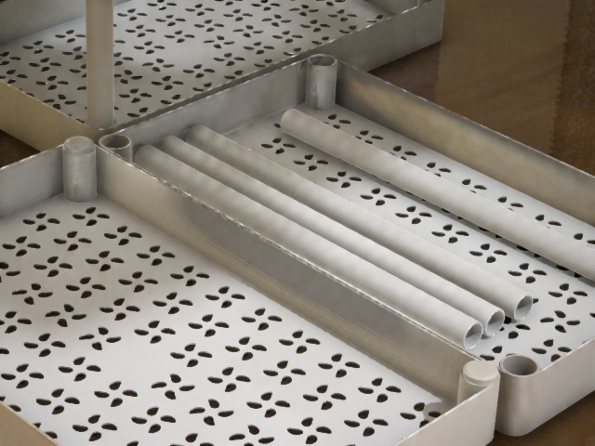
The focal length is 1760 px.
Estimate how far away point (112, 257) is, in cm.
97.8
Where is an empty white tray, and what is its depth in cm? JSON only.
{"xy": [59, 190], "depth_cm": 103.5}
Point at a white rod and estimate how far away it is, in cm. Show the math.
Position in the image: (584, 260)
Edges: (435, 205), (447, 180)
Span in the image = sqrt((447 - 435)^2 + (205 - 180)^2) = 28 px
Actual span: about 1.6 cm
Distance from the camera = focal length * actual span / span in the image = 1760 * 1.6 / 28 = 100.6 cm
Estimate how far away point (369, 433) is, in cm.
85.7
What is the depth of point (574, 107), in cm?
117.5
